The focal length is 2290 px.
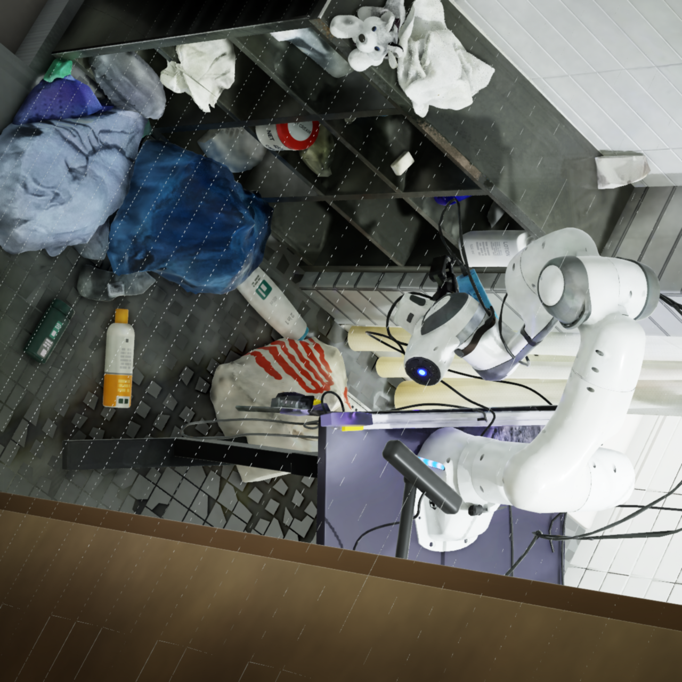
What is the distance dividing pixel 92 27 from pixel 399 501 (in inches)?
48.48

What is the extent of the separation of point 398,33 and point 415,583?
1.327m

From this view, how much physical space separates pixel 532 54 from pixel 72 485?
4.434ft

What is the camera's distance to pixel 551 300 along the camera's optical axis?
3.759 meters

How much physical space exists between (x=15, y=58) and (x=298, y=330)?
0.885 meters

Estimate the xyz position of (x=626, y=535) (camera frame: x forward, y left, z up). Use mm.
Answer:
(3850, -481, -328)

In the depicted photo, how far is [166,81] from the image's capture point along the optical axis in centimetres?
448.3

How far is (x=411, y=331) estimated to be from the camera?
4269 millimetres

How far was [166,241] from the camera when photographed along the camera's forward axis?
472.6 centimetres

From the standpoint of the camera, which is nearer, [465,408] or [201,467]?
[465,408]

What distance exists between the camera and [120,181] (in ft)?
15.357

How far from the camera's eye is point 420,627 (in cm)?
299.7

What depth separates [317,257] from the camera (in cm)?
504.5

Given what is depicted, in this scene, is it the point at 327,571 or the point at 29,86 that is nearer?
the point at 327,571

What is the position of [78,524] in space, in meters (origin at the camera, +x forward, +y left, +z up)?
(3.743, 0.430, -0.300)

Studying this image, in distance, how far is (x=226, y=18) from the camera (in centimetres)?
421.6

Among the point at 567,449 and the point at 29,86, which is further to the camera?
the point at 29,86
